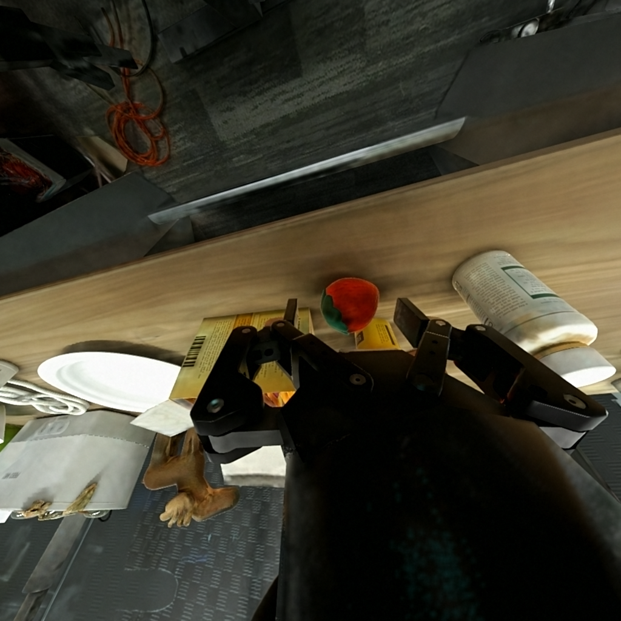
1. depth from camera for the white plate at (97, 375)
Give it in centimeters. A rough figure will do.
About 30 centimeters
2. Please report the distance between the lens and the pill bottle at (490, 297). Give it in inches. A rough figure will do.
About 6 inches
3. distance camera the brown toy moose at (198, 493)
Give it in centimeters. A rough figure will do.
About 37 centimeters
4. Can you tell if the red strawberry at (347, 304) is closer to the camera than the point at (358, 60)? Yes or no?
Yes
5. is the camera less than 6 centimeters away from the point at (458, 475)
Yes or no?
Yes
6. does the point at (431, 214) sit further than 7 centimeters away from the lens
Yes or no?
Yes
